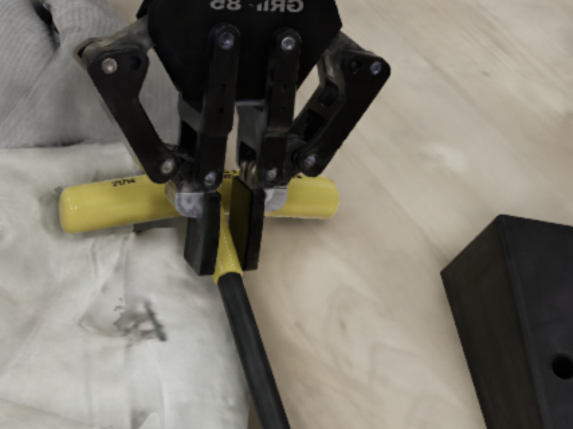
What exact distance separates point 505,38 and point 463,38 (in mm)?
27

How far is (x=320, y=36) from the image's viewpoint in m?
0.38

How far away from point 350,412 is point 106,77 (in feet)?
0.55

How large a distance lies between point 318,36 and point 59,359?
163 mm

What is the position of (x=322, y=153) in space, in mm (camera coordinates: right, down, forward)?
(15, -26, 395)

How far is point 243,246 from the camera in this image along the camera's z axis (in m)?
0.40

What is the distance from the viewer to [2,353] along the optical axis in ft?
1.20

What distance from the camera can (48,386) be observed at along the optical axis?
0.35m

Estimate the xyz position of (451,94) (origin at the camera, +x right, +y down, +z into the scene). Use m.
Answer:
(0.094, -0.068, 0.531)

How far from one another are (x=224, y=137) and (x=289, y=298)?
88mm

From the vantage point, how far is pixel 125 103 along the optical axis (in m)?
0.35

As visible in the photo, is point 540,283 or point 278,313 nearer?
point 540,283

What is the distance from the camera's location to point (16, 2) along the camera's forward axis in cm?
47.9

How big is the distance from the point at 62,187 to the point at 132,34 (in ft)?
0.29

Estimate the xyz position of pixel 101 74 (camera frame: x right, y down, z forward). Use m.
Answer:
(-0.069, -0.052, 0.343)

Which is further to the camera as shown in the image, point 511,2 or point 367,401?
point 511,2

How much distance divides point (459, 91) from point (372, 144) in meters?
0.07

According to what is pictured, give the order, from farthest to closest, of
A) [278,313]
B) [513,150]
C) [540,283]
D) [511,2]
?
[511,2] > [513,150] > [278,313] > [540,283]

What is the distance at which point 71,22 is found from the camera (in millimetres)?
450

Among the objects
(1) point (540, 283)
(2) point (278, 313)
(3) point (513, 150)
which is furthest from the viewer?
(3) point (513, 150)

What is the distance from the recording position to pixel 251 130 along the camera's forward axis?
0.39 m

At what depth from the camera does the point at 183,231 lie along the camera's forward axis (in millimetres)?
420
